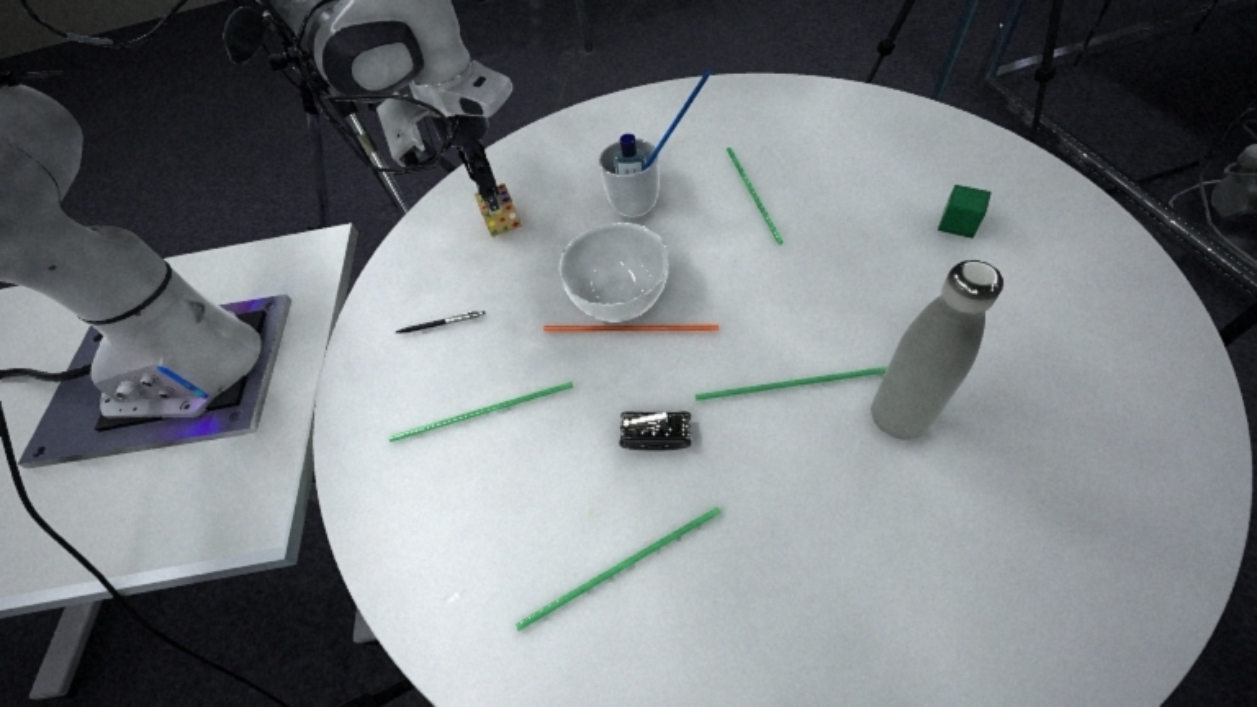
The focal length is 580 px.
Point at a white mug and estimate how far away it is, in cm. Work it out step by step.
Position in the image: (637, 198)
Edge pixels: (602, 179), (659, 179)
Span in the image = 659 - 602 = 57 px
Actual span ≈ 8.9 cm
Depth = focal length × actual span / span in the image = 580 × 8.9 / 57 = 90.6 cm
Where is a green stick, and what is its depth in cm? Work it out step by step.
Position in the image: (666, 540)
Edge pixels: (517, 627), (719, 509)
Span in the image = √((719 - 517)² + (627 - 509)²) = 234 px
Actual span ≈ 24.9 cm
Depth = focal length × actual span / span in the image = 580 × 24.9 / 234 = 61.7 cm
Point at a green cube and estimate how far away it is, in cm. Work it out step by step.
Position in the image: (964, 207)
Edge pixels: (957, 235), (972, 188)
Span in the image = √((972 - 957)² + (235 - 188)²) = 49 px
Actual span ≈ 6.8 cm
Depth = focal length × actual span / span in the image = 580 × 6.8 / 49 = 80.5 cm
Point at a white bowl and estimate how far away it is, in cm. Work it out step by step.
Position in the image: (626, 264)
Edge pixels: (559, 272), (667, 272)
Span in the image = 667 - 559 = 108 px
Actual span ≈ 14.9 cm
Depth = focal length × actual span / span in the image = 580 × 14.9 / 108 = 80.0 cm
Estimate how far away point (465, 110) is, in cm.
75.0
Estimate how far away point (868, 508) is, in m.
0.637
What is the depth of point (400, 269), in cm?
94.6
